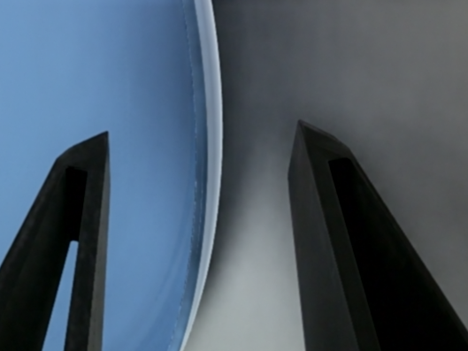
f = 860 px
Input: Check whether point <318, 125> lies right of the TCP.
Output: yes
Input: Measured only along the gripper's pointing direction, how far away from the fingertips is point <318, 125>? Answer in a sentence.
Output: The forward distance from the fingertips along the gripper's pointing direction to point <318, 125> is 1.8 cm.
